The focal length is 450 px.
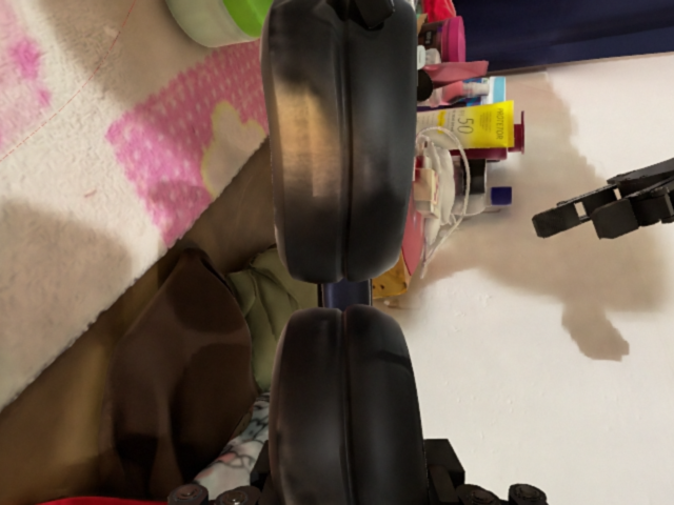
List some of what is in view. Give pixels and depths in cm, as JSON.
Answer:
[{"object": "black headphones", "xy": [320, 63], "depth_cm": 8.3}, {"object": "white charger", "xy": [424, 203], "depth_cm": 51.8}, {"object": "white cable", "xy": [468, 178], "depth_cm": 55.9}]

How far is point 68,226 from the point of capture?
189 mm

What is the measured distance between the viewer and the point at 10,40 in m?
0.166

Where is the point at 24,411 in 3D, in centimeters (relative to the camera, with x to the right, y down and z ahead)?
(-12.1, 6.2, 17.6)

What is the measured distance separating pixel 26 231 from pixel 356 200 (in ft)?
0.486

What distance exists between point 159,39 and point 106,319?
145 mm

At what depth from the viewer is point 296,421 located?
0.091 meters

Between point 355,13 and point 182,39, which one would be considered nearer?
point 355,13

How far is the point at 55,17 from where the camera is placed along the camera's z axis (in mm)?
182

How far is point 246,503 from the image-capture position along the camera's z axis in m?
0.089

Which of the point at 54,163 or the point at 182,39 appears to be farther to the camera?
the point at 182,39

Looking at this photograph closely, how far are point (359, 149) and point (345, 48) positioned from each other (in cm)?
2.0

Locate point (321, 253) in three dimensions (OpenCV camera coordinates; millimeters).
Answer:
(-3, 0, 97)

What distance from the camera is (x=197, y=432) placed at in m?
0.232

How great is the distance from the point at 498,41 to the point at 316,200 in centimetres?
95.9

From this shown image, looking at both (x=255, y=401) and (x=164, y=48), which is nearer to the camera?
(x=164, y=48)

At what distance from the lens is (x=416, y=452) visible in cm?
9.2

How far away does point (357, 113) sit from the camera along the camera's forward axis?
8.2 centimetres
